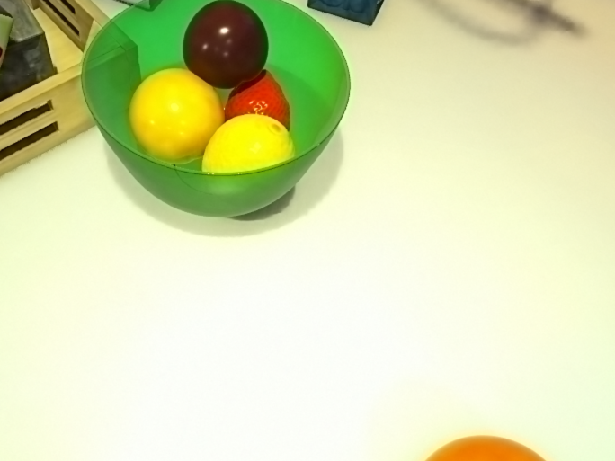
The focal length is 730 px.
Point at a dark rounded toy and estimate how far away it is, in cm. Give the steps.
Location: (226, 46)
Opposite edges: (191, 19), (262, 69)
Size in the image = √((262 - 191)² + (69 - 19)²) = 87 px
Physical size ≈ 5.3 cm
Depth = focal length × physical size / size in the image = 730 × 5.3 / 87 = 44.5 cm
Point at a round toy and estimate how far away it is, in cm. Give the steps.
Location: (164, 110)
Opposite edges: (149, 155), (198, 77)
Size in the image = √((198 - 149)² + (155 - 77)²) = 92 px
Physical size ≈ 5.7 cm
Depth = focal length × physical size / size in the image = 730 × 5.7 / 92 = 45.2 cm
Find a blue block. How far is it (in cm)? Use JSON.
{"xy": [359, 2], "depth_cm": 56.5}
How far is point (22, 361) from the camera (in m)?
0.40
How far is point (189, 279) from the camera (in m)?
0.43
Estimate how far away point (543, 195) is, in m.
0.48
